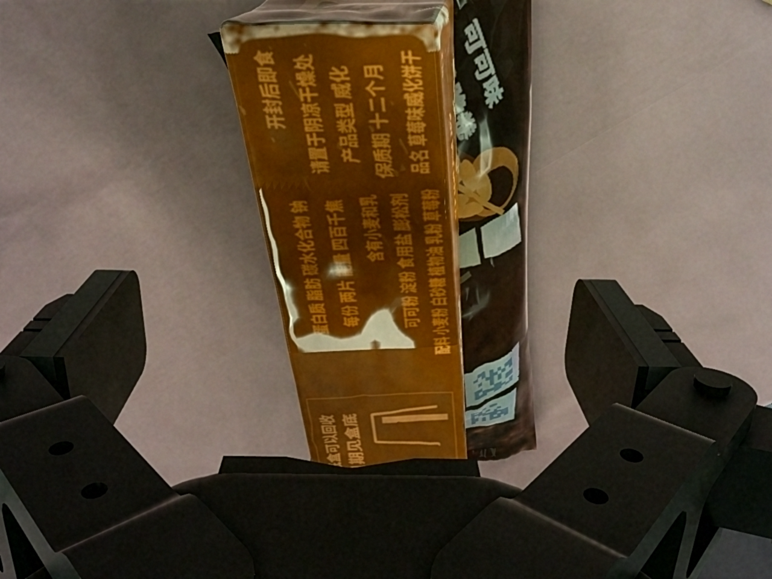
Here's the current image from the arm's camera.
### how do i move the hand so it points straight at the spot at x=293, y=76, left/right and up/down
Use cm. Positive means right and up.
(-1.5, 4.1)

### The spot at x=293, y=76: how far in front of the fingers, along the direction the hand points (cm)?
3.3

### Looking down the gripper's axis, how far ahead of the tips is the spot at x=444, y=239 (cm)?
3.9

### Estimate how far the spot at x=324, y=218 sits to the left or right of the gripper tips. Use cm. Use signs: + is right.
-0.9

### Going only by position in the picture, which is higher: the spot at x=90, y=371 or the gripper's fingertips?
the gripper's fingertips

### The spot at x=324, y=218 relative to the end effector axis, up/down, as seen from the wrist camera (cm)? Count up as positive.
0.6

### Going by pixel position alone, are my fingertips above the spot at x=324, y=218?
no

